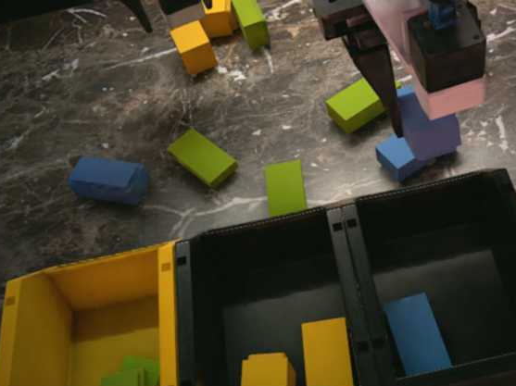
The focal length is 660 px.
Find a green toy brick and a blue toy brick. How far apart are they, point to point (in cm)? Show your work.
Green toy brick: at (207, 155), depth ≈ 58.9 cm
Blue toy brick: at (107, 184), depth ≈ 57.3 cm
Gap in the image plane ≈ 8.8 cm
Depth gap = 58.9 - 57.3 = 1.6 cm
Distance = sqrt(gap in the image plane^2 + depth gap^2) = sqrt(8.8^2 + 1.6^2) = 8.9 cm
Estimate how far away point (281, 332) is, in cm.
49.3
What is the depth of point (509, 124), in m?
0.581
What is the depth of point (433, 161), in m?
0.569
